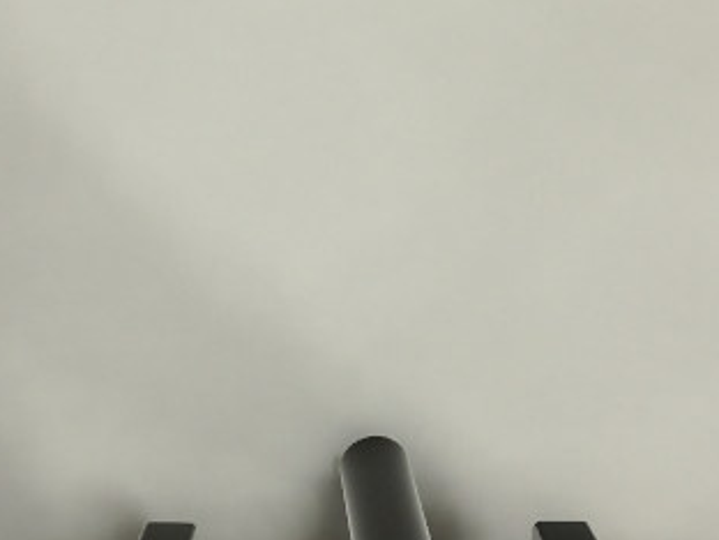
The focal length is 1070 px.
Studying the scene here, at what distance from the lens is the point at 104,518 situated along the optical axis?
16.6cm

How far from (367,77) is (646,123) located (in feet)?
0.133

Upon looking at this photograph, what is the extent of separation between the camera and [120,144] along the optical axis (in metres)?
0.144

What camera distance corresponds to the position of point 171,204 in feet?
0.485

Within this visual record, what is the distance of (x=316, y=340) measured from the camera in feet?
0.519

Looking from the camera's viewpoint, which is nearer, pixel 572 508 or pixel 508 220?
pixel 508 220

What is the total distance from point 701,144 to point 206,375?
0.079 meters

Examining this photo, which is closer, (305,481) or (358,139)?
(358,139)

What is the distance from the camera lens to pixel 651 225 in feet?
0.516

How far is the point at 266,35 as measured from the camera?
14.0cm

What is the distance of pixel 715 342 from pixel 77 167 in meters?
0.099

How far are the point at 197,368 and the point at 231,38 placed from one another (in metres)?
0.049

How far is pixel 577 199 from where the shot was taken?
0.154 metres

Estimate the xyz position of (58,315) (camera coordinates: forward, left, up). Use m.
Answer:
(0.152, 0.043, -0.006)

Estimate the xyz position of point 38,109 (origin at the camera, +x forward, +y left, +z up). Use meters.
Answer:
(0.141, 0.043, 0.021)

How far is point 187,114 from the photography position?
0.143 m
